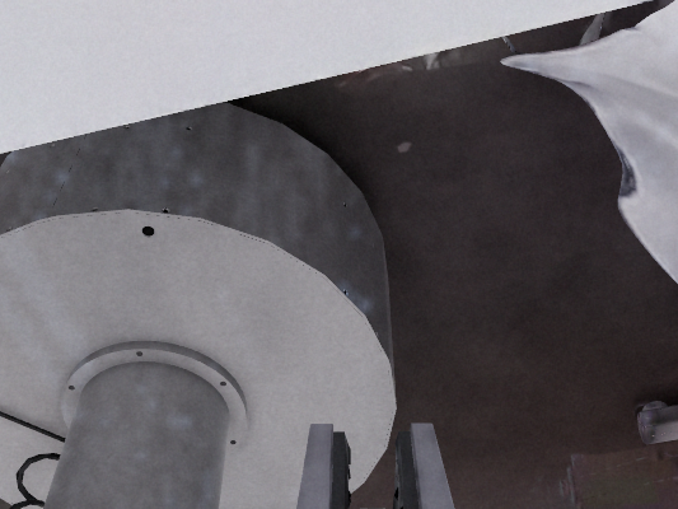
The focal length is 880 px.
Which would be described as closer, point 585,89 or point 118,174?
point 585,89

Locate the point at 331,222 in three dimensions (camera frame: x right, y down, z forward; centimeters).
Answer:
(-0.8, -3.3, 91.0)

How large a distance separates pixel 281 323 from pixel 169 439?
0.152 m

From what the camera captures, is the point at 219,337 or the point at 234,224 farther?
the point at 219,337

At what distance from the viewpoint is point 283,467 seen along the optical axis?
1.001 m

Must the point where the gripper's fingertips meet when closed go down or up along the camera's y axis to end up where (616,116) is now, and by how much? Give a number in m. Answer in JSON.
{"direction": "up", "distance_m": 0.083}

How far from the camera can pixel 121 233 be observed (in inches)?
31.61

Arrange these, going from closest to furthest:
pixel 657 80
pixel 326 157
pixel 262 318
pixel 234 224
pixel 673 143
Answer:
pixel 657 80, pixel 673 143, pixel 234 224, pixel 262 318, pixel 326 157

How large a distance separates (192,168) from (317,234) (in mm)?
136

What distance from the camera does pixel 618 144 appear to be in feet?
0.913

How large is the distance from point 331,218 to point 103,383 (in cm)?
28.1

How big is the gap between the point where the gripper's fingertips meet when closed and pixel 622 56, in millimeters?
129

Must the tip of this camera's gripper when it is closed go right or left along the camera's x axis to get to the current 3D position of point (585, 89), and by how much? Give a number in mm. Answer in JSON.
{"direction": "right", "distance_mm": 70}

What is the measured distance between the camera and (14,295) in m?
0.848

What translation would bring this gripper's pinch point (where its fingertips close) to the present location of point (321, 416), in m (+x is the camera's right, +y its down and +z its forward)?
(-0.025, 0.133, 0.792)

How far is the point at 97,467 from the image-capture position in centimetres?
78.1

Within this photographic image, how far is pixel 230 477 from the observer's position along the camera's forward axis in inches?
39.84

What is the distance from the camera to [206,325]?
0.870 meters

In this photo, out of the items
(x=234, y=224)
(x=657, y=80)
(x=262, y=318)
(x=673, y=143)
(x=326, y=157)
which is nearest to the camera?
(x=657, y=80)

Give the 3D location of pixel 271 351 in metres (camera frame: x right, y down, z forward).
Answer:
(-0.068, 0.098, 0.892)

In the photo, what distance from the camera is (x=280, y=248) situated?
813 millimetres

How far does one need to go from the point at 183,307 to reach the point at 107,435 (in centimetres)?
13.8

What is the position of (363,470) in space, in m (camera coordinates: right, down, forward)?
(0.027, 0.244, 1.003)

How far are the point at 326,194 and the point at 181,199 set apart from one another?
0.184m

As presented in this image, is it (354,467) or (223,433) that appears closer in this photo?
(223,433)

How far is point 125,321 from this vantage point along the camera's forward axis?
2.846ft

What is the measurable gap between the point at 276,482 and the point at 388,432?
0.502 ft
